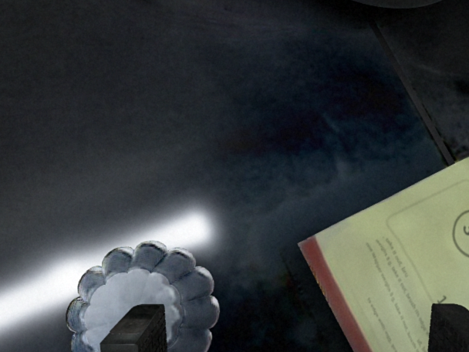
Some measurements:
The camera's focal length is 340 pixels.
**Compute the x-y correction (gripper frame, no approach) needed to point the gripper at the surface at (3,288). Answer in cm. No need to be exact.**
12 centimetres left, then 1 centimetre down

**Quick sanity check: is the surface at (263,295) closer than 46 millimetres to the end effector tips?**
no

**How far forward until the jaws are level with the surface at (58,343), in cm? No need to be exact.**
5 centimetres

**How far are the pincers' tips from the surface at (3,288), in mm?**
134 millimetres

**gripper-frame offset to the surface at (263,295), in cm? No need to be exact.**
1 centimetre left, then 2 centimetres down, then 7 centimetres forward

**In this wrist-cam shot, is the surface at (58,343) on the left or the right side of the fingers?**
left

